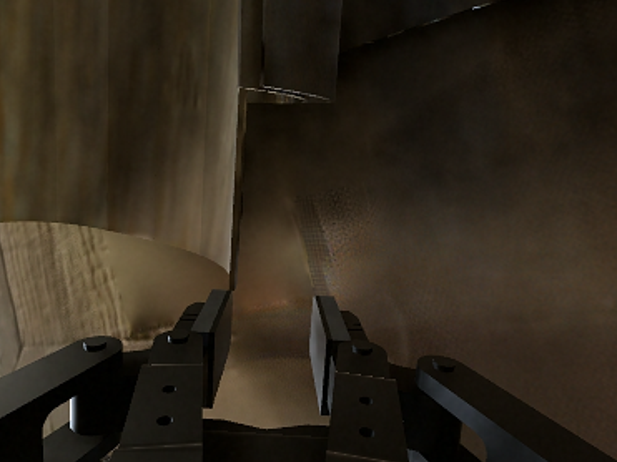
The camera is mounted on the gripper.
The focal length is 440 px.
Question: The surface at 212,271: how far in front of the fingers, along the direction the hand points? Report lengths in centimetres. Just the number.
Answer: 11.8

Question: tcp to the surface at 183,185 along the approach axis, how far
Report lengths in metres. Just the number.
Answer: 0.109

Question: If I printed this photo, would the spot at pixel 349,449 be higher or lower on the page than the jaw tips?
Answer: lower

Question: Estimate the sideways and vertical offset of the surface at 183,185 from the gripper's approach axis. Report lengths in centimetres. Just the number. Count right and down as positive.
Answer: [-5.2, -3.6]

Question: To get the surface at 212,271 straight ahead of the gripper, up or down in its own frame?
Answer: down

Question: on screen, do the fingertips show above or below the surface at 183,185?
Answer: below

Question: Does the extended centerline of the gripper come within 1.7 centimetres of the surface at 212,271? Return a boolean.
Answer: false

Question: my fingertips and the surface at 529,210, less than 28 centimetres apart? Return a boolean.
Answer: true

